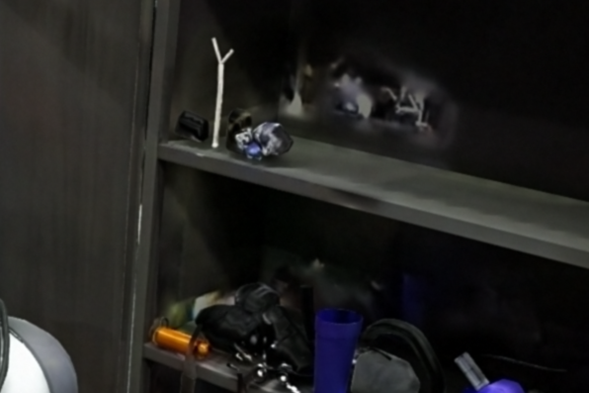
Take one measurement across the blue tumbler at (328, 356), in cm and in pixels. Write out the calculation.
True size ≈ 6.6 cm
Edge pixels: (315, 356), (353, 357)
Size in the image = sqrt((353 - 315)^2 + (357 - 356)^2) = 38 px
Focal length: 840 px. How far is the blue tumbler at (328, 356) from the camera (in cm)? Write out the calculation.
Depth = focal length * true size / size in the image = 840 * 6.6 / 38 = 145.9 cm
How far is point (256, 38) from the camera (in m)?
1.713
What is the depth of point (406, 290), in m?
1.803
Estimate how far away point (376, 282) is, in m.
1.833
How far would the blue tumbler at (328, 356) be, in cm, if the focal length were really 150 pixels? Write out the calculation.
Depth = focal length * true size / size in the image = 150 * 6.6 / 38 = 26.1 cm
